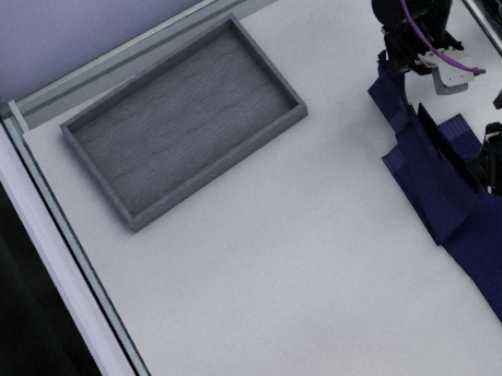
I want to know how far the box located at (138, 131) is from the camera.
Answer: About 8 feet
Would the box located at (138, 131) make it through a 1 foot-wide passage? Write 1 for yes and 0 for no.
Answer: 1
Okay, and how long is the box located at (138, 131)?
Answer: About 1 foot
